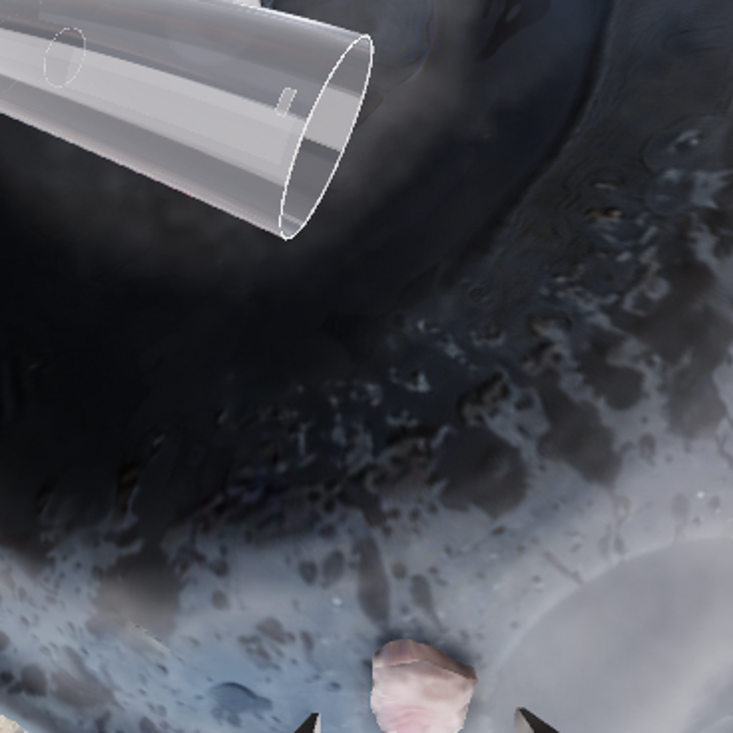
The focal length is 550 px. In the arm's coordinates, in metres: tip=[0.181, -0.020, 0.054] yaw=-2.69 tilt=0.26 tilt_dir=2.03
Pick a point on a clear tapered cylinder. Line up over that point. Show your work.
Clear tapered cylinder: pixel (287, 80)
Going straight down, the gripper lands at: (416, 702)
Offset right in the picture ≈ -0.040 m
Offset up in the picture ≈ 0.169 m
Picture right, in the arm's axes = (cos(yaw), sin(yaw)) = (cos(-2.69), sin(-2.69)) = (-0.900, -0.436)
Picture up, in the arm's axes = (-sin(yaw), cos(yaw)) = (0.436, -0.900)
Move = offset right × picture right + offset up × picture up = -0.040 × (-0.900, -0.436) + 0.169 × (0.436, -0.900) = (0.110, -0.135) m
Target = tip + move = (0.181, -0.020) + (0.110, -0.135) = (0.291, -0.155) m
Distance to move = √(0.110² + (-0.135)²) = 0.174 m
Lined up already (within 0.02 m)? 0.174 ≥ 0.02, so no
